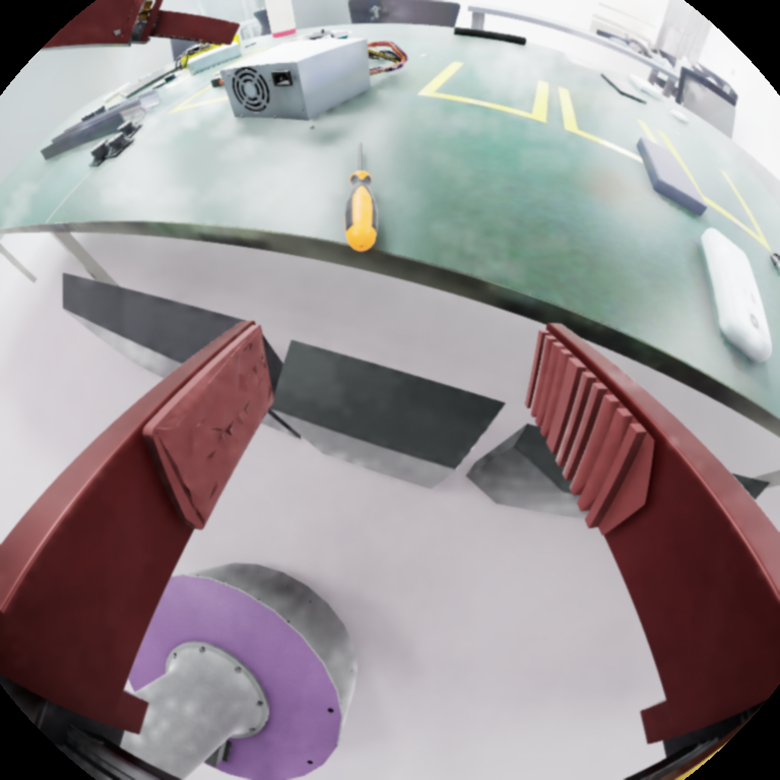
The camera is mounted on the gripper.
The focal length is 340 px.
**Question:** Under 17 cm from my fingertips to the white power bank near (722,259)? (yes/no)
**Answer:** No

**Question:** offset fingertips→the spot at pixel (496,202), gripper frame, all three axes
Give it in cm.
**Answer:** 8.1 to the right, then 5.2 up, then 22.3 forward

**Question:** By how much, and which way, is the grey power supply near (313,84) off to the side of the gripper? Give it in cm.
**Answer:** 10.6 to the left

